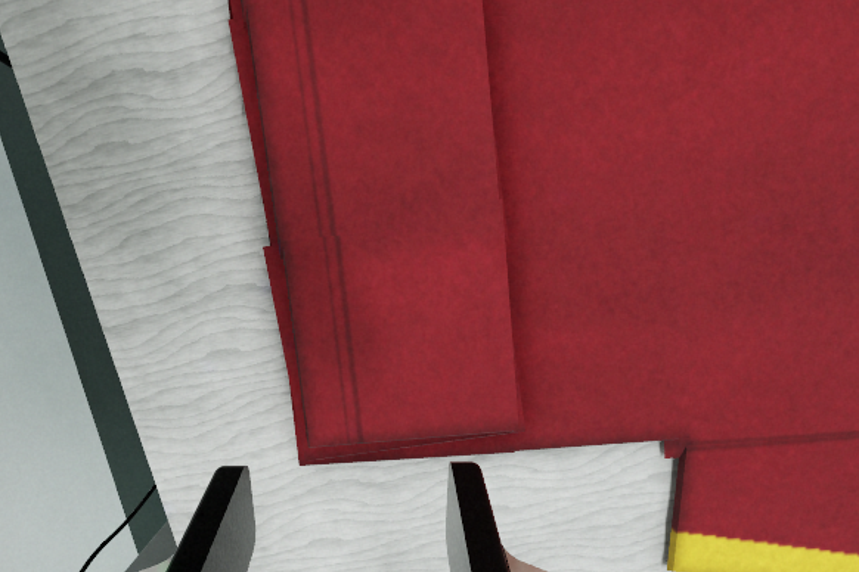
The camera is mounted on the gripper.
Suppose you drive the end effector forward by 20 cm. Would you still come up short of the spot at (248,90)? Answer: no
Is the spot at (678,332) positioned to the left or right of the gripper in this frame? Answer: The answer is right.
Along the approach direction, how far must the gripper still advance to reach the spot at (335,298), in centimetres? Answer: Close to 6.8 cm.
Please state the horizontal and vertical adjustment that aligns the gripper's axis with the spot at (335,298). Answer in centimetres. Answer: The gripper should go 0.9 cm to the left and 2.2 cm up.
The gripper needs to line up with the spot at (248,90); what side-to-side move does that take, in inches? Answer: It comes to 1.5 in to the left.
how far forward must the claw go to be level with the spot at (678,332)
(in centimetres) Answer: About 6.8 cm.
